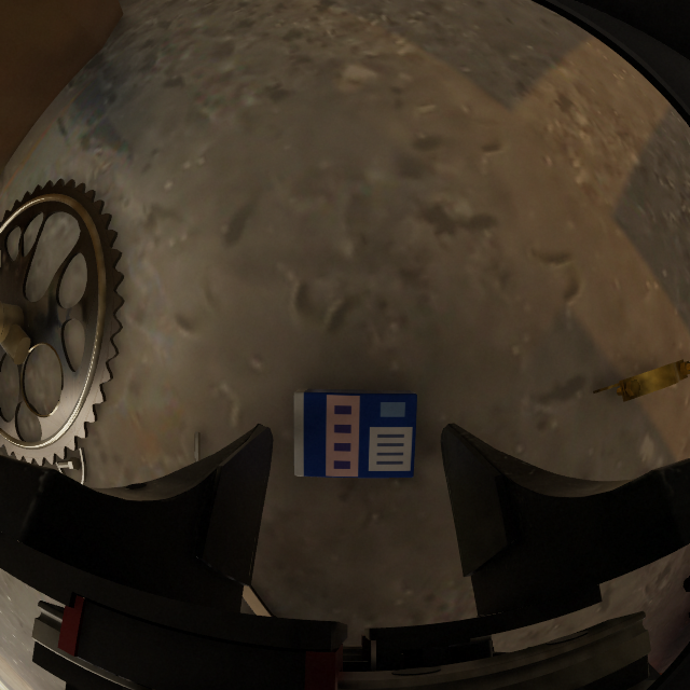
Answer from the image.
Find the depth of the small blue box at (x=380, y=418).
153 millimeters
Say the depth of the brass clamp at (x=639, y=388).
141 millimeters
What's nearer the camera in this picture, the bicycle chainring at (x=72, y=414) or pixel (x=677, y=478)?
Pixel (x=677, y=478)
The bicycle chainring at (x=72, y=414) from the brass clamp at (x=639, y=388), distance?
331 millimeters
So how far away from us is pixel (x=245, y=499) in this picture?
108 millimeters
